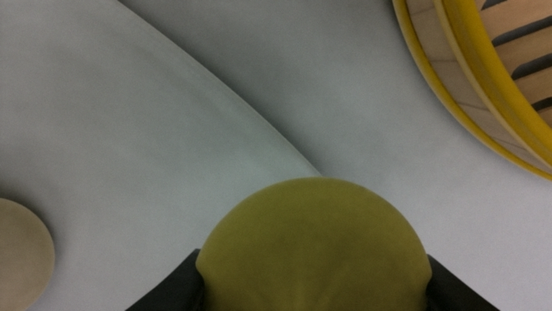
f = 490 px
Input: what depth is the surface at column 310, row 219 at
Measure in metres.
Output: Roughly 0.094 m from the viewpoint.
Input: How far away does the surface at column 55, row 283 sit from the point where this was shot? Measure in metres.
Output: Depth: 0.215 m.
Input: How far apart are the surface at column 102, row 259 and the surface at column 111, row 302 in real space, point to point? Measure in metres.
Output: About 0.020 m.
